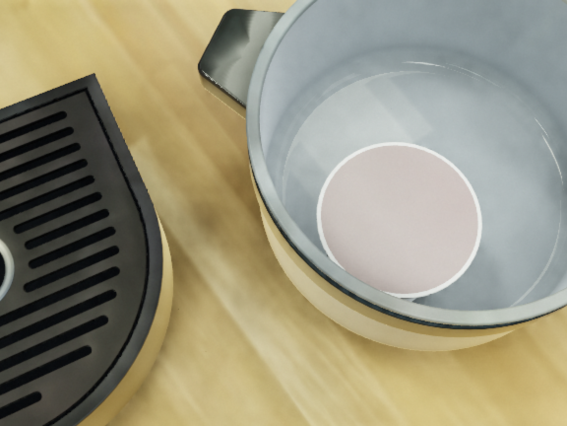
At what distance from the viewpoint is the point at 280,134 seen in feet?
0.94

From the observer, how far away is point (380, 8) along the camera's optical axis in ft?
0.89

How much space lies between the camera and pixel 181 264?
275 mm

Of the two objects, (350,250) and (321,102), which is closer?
(350,250)

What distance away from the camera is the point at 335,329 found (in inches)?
10.53

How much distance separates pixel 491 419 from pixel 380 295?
3.19 inches

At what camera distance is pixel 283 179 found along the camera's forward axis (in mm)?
283

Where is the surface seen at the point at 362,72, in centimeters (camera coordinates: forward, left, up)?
(30.0, -3.1, 5.5)

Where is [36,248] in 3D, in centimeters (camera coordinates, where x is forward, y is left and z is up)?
(24.5, 7.7, -1.1)

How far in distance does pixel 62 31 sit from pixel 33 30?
1.1 centimetres

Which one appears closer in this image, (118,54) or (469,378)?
(469,378)

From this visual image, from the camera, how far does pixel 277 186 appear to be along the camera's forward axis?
0.925ft

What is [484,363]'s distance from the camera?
26.4cm

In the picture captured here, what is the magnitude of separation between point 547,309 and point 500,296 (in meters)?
0.06

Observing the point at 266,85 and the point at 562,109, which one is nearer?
the point at 266,85

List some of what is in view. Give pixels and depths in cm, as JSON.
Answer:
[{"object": "pale pinkish-grey disc", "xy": [397, 212], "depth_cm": 23.2}]

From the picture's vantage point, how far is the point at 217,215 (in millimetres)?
282

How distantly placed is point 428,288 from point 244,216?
8.3 cm
